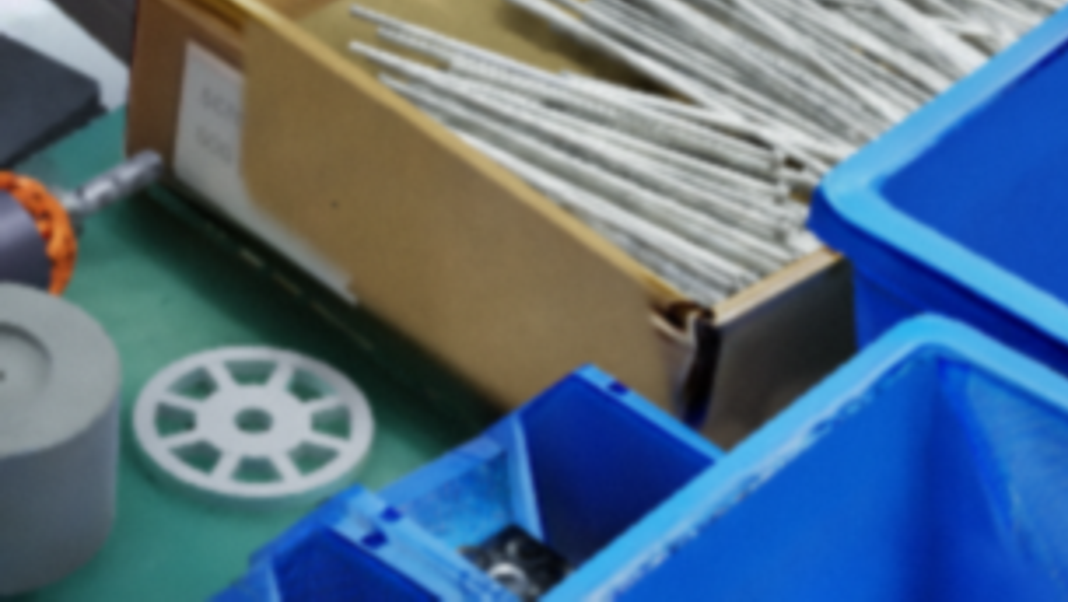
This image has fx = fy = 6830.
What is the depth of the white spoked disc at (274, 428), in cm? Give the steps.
True span ≈ 7.3 cm
Opposite edges: (133, 428), (370, 428)
Span in the image = 370 − 133 = 237 px
Distance from the camera = focal length × true span / span in the image = 6830 × 7.3 / 237 = 210.4 cm
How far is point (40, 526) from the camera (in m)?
2.042
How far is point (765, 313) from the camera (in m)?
2.062
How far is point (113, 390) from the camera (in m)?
2.049
